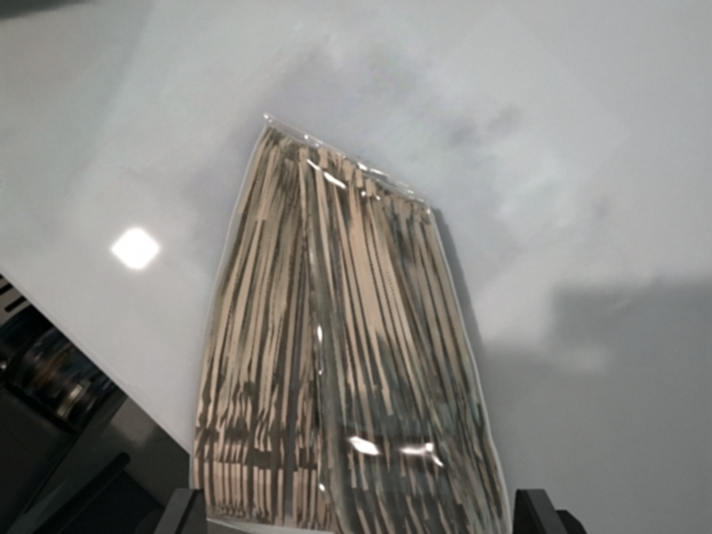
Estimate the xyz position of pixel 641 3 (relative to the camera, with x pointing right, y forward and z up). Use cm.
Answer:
(14.9, 28.9, 13.7)

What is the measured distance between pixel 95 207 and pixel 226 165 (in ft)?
0.24

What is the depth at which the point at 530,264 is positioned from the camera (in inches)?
11.67

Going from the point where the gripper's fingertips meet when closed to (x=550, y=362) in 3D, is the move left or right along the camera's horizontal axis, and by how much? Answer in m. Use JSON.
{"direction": "right", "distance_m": 0.104}

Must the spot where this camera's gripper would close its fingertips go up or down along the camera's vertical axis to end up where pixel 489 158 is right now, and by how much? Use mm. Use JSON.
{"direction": "up", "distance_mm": 125}

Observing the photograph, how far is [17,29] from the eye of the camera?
289 mm

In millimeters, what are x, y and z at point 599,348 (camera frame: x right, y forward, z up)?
(131, 299, -44)

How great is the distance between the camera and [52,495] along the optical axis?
60.5 cm

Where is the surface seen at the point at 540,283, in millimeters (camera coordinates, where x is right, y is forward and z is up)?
(99, 297, -9)

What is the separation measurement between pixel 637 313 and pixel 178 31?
11.21 inches

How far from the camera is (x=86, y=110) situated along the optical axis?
0.956 feet

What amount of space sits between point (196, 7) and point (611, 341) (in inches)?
11.08

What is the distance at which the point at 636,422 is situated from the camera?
0.30 m

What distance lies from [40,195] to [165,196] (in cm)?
6.6

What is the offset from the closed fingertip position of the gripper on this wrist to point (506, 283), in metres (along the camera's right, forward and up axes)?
(0.079, 0.137, 0.059)

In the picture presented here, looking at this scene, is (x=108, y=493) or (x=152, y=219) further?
(x=108, y=493)

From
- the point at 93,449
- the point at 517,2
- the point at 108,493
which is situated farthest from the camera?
the point at 93,449

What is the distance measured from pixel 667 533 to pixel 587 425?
7.5cm

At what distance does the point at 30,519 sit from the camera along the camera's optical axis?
58.6 centimetres

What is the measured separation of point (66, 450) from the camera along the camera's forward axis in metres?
0.52

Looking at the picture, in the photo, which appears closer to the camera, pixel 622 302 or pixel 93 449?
pixel 622 302

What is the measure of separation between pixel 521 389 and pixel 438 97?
0.531 ft

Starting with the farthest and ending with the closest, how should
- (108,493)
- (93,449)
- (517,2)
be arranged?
(93,449) → (108,493) → (517,2)

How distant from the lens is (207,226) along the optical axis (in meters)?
0.29

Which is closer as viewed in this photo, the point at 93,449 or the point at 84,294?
the point at 84,294

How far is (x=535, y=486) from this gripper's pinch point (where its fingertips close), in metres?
0.18

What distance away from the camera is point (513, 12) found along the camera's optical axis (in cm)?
28.9
